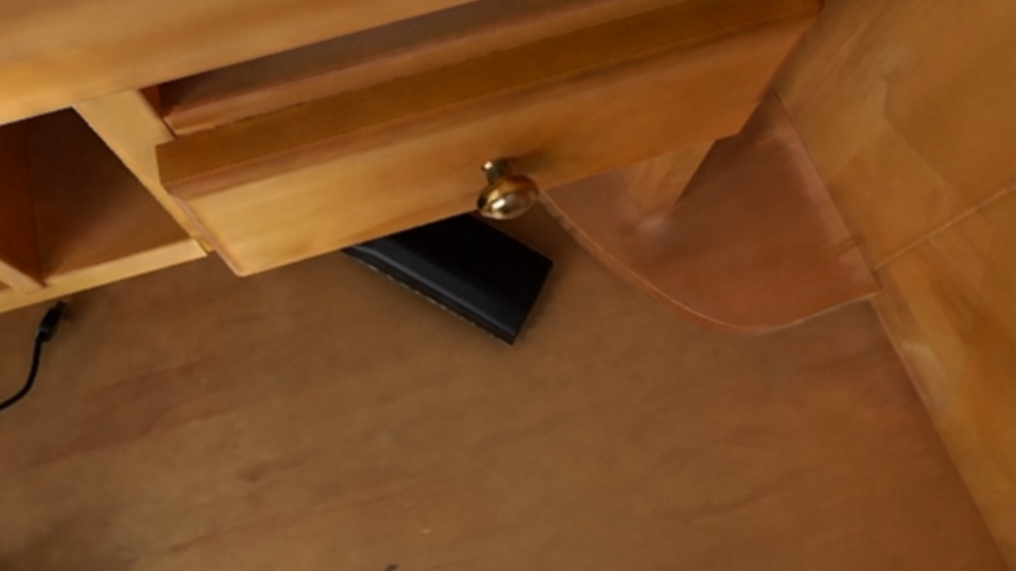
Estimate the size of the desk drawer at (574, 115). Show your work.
True size ≈ 20.5 cm
Endpoints: (190, 220), (791, 56)
Size in the image = √((791 − 190)² + (220 − 56)²) = 623 px
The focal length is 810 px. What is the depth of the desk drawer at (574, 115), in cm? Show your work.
Depth = focal length × true size ÷ size in the image = 810 × 20.5 ÷ 623 = 26.7 cm
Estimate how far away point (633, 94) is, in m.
0.263
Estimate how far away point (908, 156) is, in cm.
38.7
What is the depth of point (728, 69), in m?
0.268
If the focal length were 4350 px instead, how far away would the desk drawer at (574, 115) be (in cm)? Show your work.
Depth = focal length × true size ÷ size in the image = 4350 × 20.5 ÷ 623 = 143.1 cm
